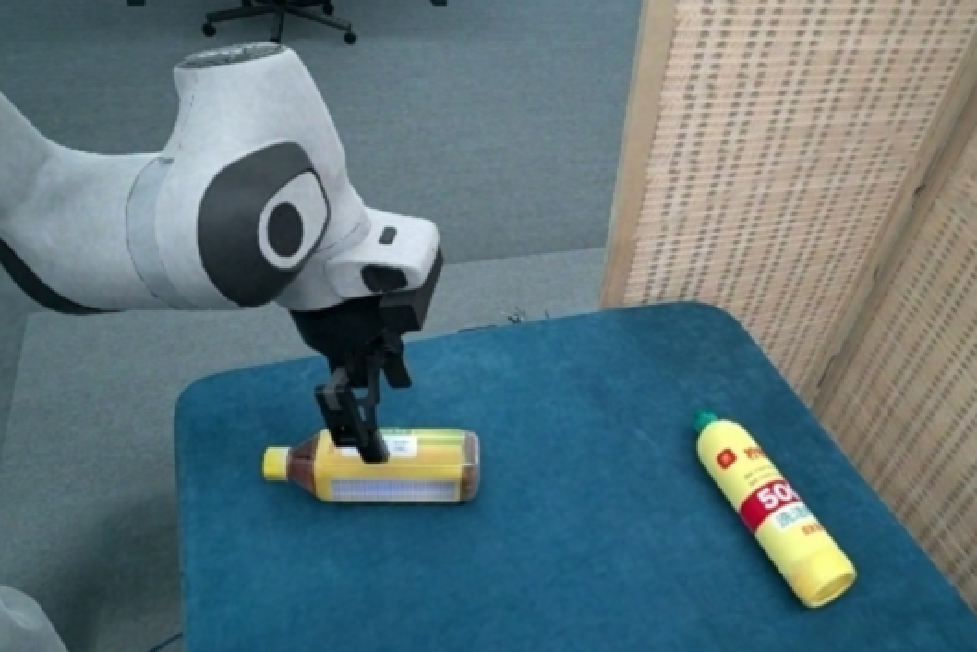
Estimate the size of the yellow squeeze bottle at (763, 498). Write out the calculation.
Physical size ≈ 20.8 cm
Edge pixels: (708, 425), (837, 596)
Size in the image = sqrt((837 - 708)^2 + (596 - 425)^2) = 214 px
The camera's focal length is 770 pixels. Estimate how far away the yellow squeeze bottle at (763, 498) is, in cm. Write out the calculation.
Distance from the camera = focal length * physical size / size in the image = 770 * 20.8 / 214 = 74.8 cm
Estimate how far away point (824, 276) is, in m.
1.21
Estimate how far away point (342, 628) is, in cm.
67.0
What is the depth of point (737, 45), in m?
0.88
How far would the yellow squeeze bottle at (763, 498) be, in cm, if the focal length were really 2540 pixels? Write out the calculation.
Distance from the camera = focal length * physical size / size in the image = 2540 * 20.8 / 214 = 246.9 cm
